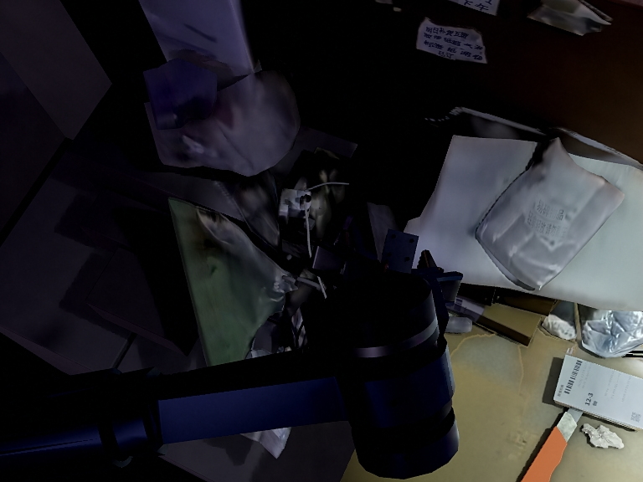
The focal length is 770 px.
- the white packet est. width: 0.13 metres.
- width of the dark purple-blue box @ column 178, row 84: 0.12 metres.
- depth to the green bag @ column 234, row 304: 1.28 metres.
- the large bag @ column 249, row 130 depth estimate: 1.26 metres.
